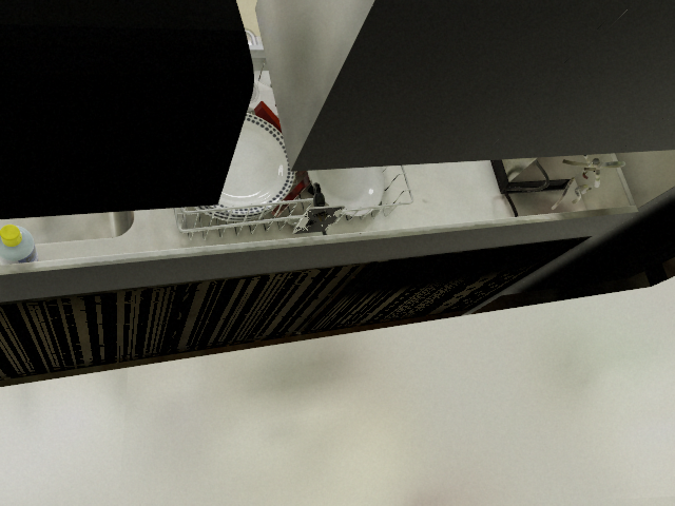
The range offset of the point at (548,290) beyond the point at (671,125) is 1.52 m.
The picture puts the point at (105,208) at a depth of 1.06 m.
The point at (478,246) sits 1.65 m from the camera.
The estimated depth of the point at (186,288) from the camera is 1.48 m.
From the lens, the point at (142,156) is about 0.90 m away.
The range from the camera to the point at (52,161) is 0.86 m.
